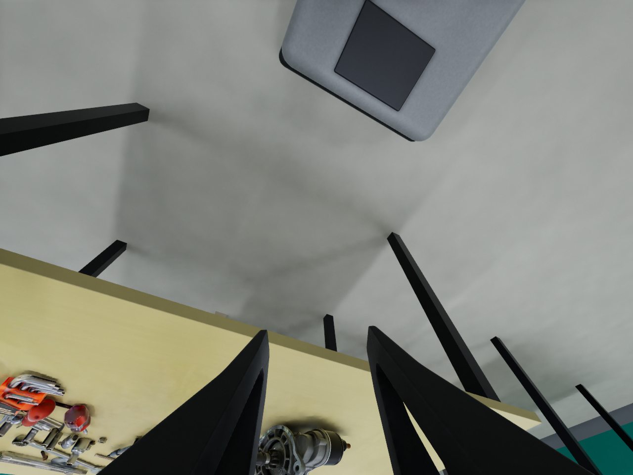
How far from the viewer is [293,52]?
590 mm

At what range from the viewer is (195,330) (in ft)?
1.039

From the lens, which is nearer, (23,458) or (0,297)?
(0,297)

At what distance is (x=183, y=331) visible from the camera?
1.039 ft

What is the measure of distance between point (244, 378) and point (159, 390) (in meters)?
0.435

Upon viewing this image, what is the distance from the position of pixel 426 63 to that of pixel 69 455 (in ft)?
3.802

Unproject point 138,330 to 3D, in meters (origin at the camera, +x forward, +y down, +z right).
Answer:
(0.313, 0.118, -0.225)

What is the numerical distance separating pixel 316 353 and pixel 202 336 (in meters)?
0.158

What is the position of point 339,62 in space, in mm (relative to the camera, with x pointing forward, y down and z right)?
(596, -422, 55)

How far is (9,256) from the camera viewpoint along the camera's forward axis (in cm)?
26.2

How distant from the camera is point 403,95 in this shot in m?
0.638

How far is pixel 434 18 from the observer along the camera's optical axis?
0.564 meters

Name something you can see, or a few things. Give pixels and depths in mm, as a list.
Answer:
- long silver metal bar (47, 464): 508 mm
- starter drive housing (335, 453): 440 mm
- small red handled screwdriver (76, 420): 385 mm

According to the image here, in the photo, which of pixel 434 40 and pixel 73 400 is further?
pixel 434 40

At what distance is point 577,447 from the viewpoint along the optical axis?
106.1 centimetres

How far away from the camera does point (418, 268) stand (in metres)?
0.902

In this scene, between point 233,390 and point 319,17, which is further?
point 319,17

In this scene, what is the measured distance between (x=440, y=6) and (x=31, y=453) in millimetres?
1273
